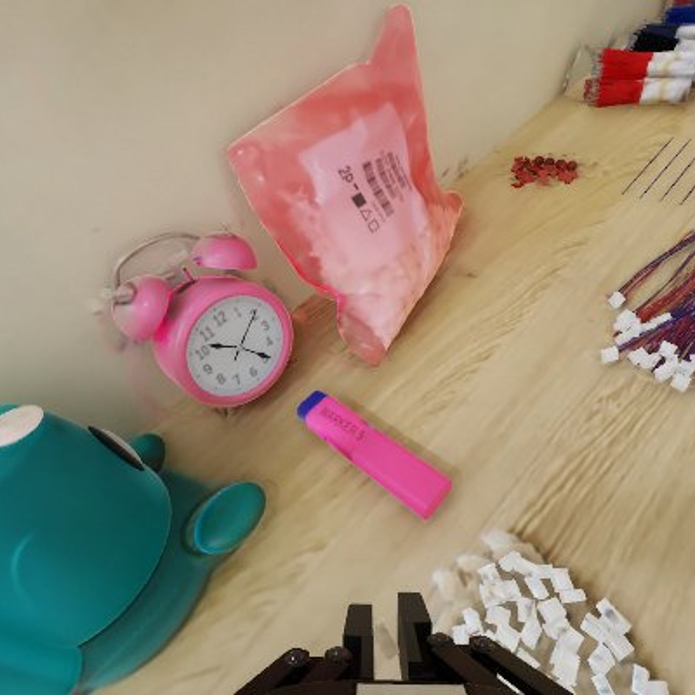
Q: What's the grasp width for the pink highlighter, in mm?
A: 25
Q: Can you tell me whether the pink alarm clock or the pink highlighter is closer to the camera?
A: pink highlighter
